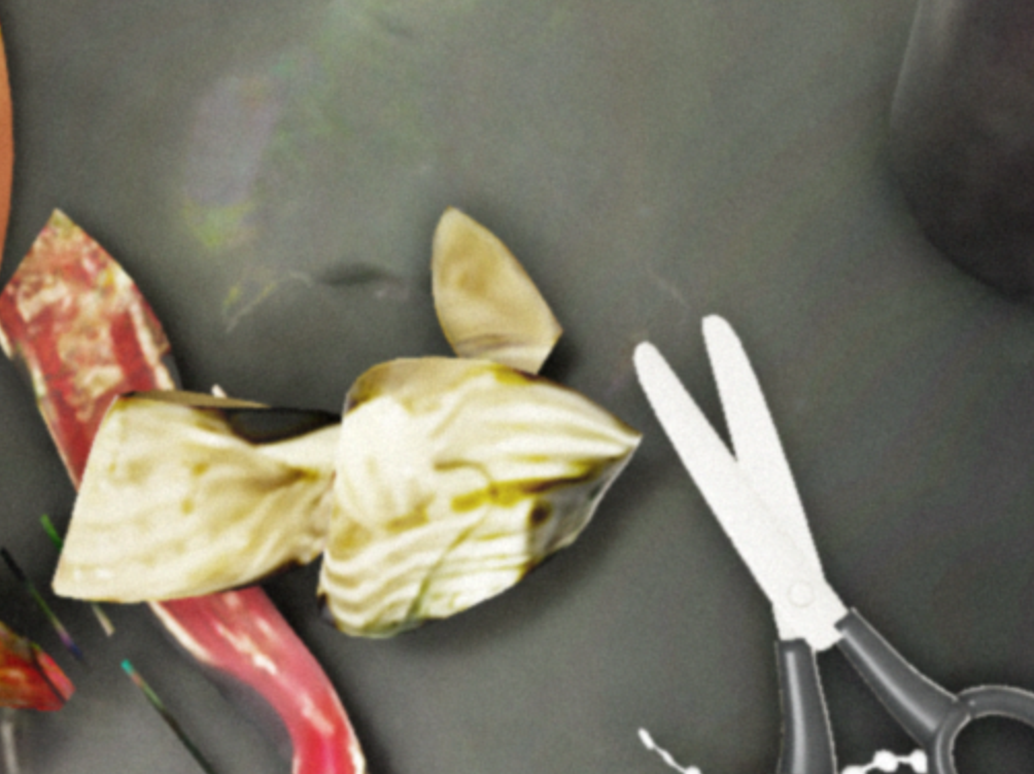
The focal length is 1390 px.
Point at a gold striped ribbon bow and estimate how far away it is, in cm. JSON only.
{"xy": [499, 460], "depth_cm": 26.6}
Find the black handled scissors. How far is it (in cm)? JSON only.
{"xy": [796, 575], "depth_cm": 28.9}
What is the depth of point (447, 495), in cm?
26.3
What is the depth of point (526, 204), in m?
0.31
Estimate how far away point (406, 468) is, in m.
0.26
